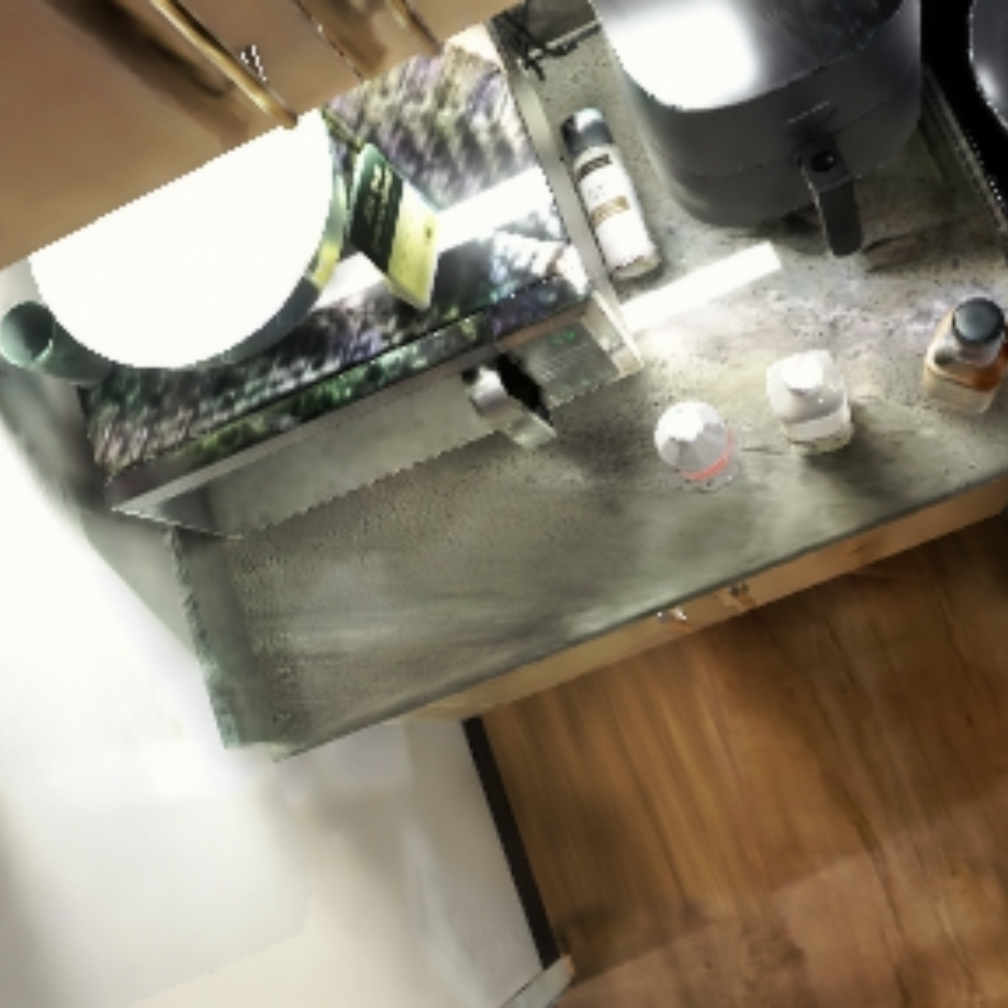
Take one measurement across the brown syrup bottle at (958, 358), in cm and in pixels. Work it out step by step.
Real size ≈ 6.5 cm
Edge pixels: (928, 348), (1003, 373)
Apparent size = √((1003 − 928)² + (373 − 348)²) = 79 px
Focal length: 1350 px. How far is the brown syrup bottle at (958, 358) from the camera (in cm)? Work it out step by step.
Depth = focal length × real size / apparent size = 1350 × 6.5 / 79 = 111.1 cm
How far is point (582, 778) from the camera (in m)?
2.20
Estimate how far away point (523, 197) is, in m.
1.14
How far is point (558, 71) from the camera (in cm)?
144.8
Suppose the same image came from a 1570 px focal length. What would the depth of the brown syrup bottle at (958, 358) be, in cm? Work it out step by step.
Depth = focal length × real size / apparent size = 1570 × 6.5 / 79 = 129.2 cm
